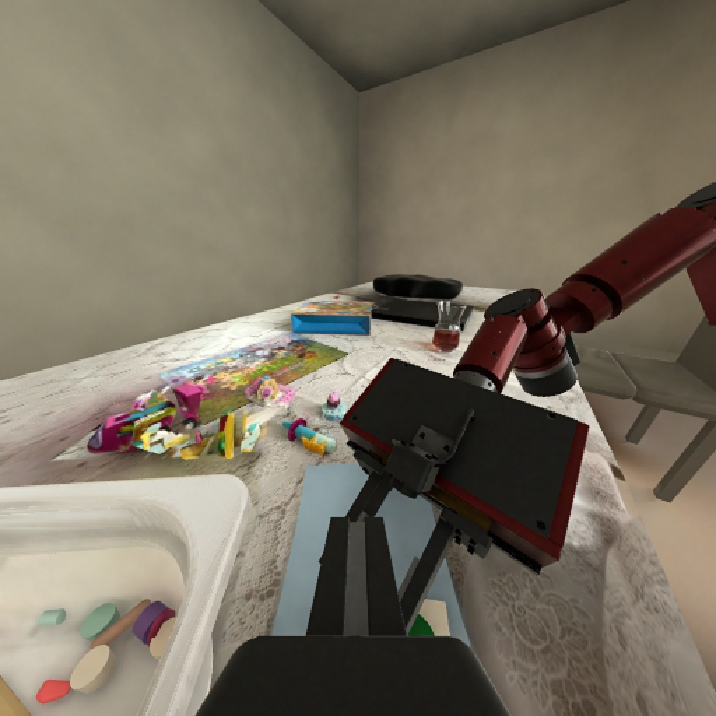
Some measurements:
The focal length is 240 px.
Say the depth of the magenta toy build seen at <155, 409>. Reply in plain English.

The magenta toy build seen at <155, 409> appears at a camera distance of 310 mm.

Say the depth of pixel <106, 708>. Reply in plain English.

Pixel <106, 708> appears at a camera distance of 128 mm.

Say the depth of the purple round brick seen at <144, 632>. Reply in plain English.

The purple round brick seen at <144, 632> appears at a camera distance of 144 mm.

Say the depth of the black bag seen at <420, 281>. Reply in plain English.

The black bag seen at <420, 281> appears at a camera distance of 1055 mm.

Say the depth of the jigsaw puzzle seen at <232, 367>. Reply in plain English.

The jigsaw puzzle seen at <232, 367> appears at a camera distance of 486 mm.

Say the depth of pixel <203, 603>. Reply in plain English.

Pixel <203, 603> appears at a camera distance of 101 mm.

